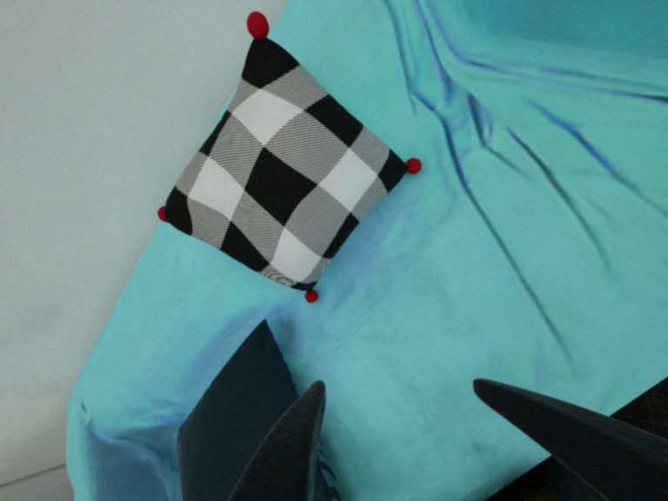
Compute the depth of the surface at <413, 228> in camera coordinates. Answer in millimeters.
That's 504 mm.
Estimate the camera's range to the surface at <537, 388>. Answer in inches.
Roughly 13.8 in.
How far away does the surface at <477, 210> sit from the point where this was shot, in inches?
Around 17.4 in.
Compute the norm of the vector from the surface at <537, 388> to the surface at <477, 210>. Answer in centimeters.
Estimated: 28.3 cm.
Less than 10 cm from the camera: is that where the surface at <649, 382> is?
Nope
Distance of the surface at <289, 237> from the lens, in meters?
The camera is 0.430 m from the surface at <289, 237>.
